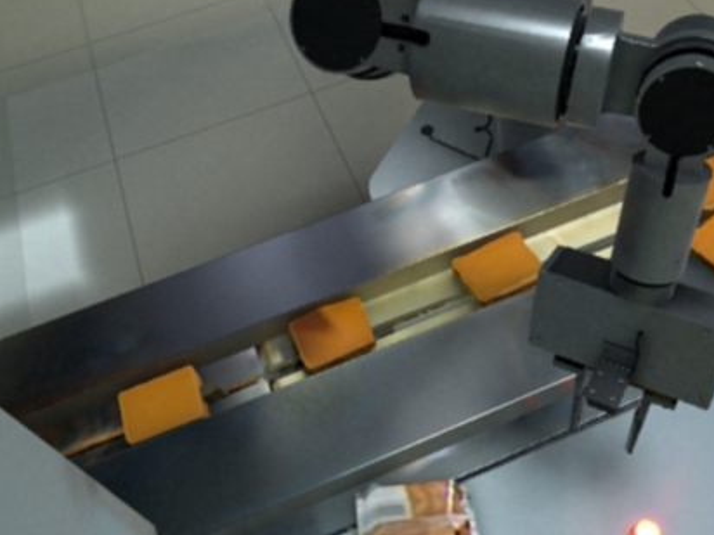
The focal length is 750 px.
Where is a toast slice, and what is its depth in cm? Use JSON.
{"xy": [350, 324], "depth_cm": 84.7}
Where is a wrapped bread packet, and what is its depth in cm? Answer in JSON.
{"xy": [397, 518], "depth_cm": 71.6}
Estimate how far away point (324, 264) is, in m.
0.89
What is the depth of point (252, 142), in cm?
218.7
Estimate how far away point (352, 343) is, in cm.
83.2
